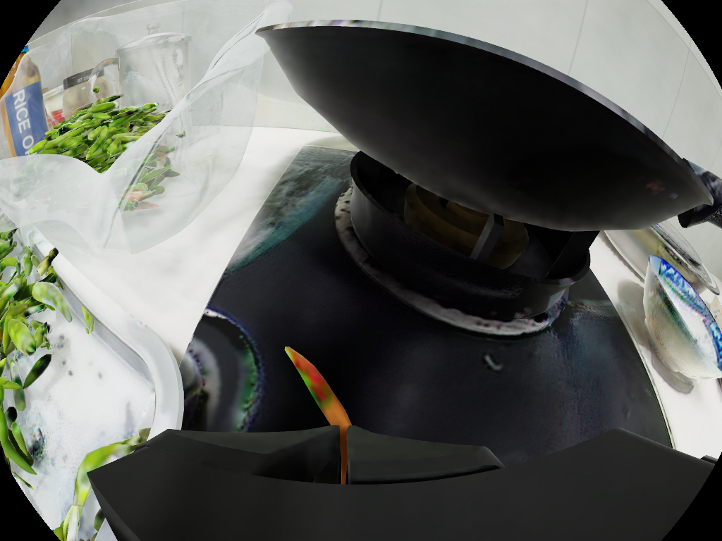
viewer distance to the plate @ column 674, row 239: 19 cm
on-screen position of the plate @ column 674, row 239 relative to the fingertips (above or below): Above
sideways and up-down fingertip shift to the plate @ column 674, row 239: Right by 40 cm and up by 12 cm
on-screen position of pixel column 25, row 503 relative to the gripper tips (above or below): Below
